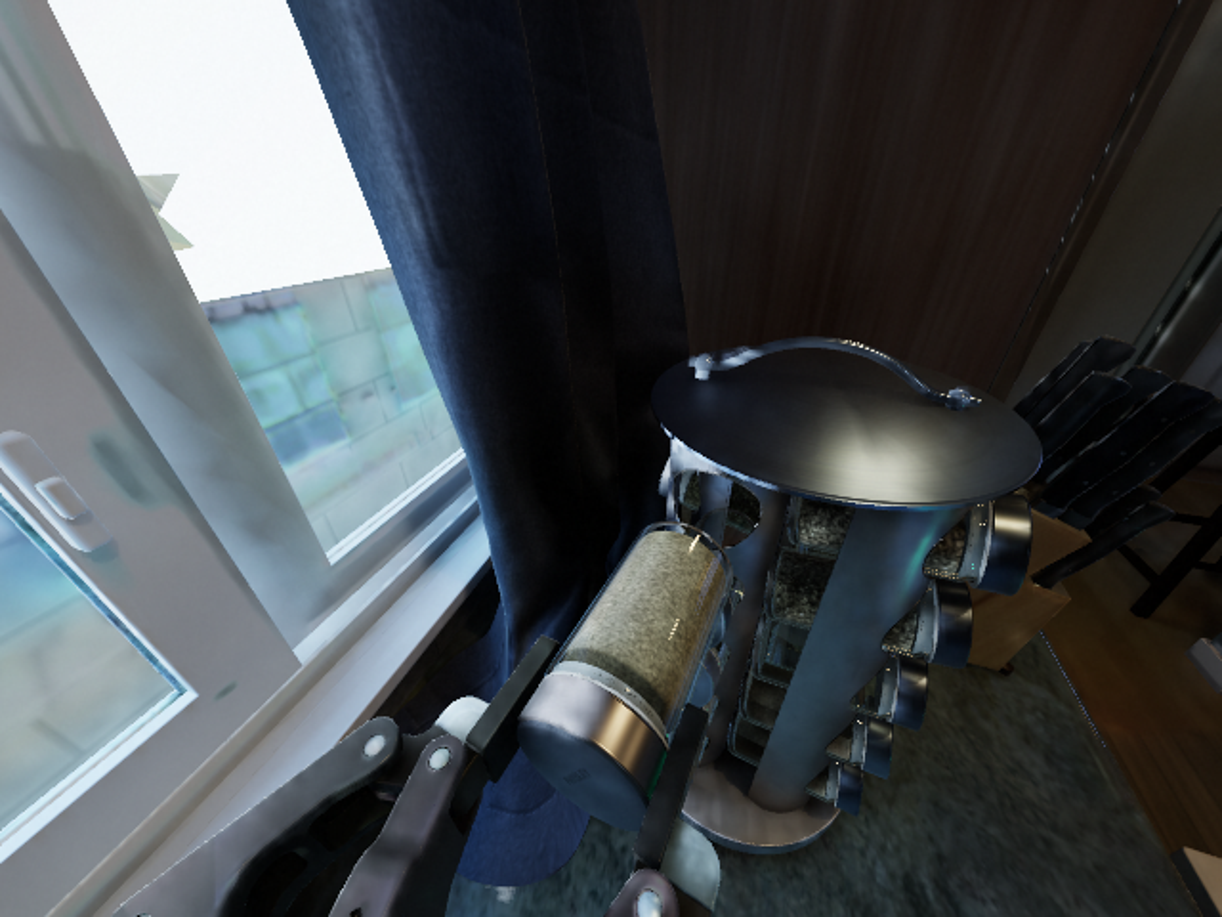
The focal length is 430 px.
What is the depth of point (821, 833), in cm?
32.5
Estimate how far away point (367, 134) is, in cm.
21.2
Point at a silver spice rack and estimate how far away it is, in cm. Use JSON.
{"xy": [850, 455], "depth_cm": 17.4}
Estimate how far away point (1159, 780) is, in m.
1.122
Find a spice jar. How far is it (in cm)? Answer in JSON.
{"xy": [667, 619], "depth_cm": 13.5}
